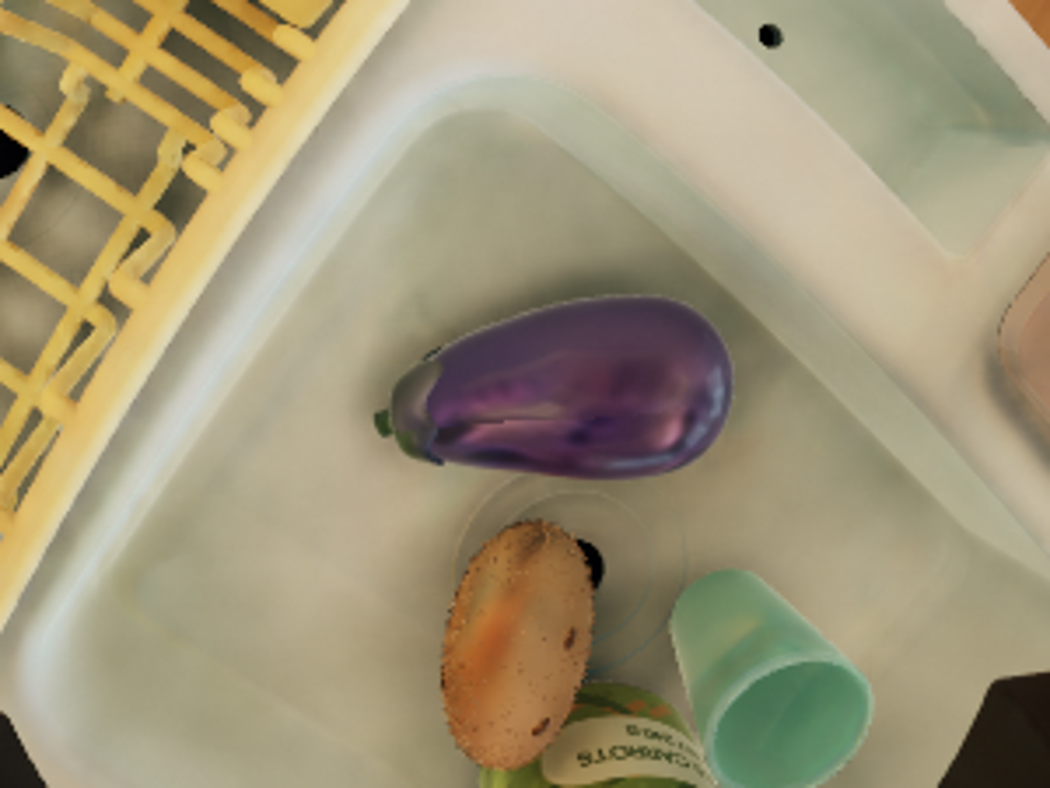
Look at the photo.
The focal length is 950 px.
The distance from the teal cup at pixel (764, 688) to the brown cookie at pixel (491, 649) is 86 mm.
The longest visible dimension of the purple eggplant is 71 mm.
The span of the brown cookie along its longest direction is 58 mm.
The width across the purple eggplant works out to 35 mm.
